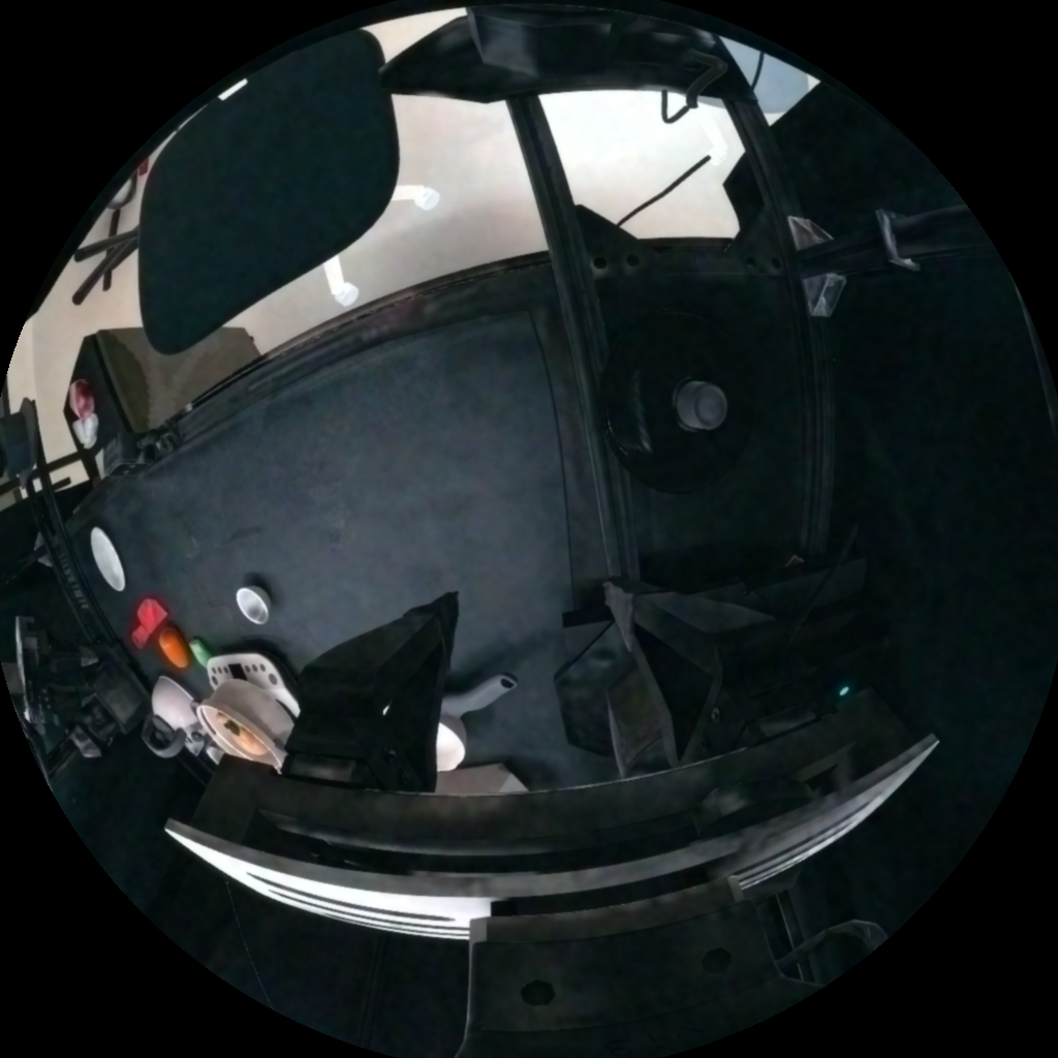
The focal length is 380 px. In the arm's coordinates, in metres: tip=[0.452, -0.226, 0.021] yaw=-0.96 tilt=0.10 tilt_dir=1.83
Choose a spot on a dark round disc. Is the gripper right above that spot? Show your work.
Dark round disc: at (680, 409)
Where the gripper would land: (534, 499)
Error right in the picture ≈ 0.089 m
Error up in the picture ≈ 0.062 m
Picture right, in the arm's axes = (cos(yaw), sin(yaw)) = (cos(-0.96), sin(-0.96)) = (0.574, -0.819)
Picture up, in the arm's axes = (-sin(yaw), cos(yaw)) = (0.819, 0.574)
Move = error right * picture right + error up * picture up = 0.089 * (0.574, -0.819) + 0.062 * (0.819, 0.574) = (0.102, -0.037) m
Goal = tip + move = (0.452, -0.226) + (0.102, -0.037) = (0.554, -0.263) m
Distance to move = sqrt(0.102^2 + (-0.037)^2) = 0.109 m
Lined up (within 0.02 m)? 0.109 >= 0.02, so no
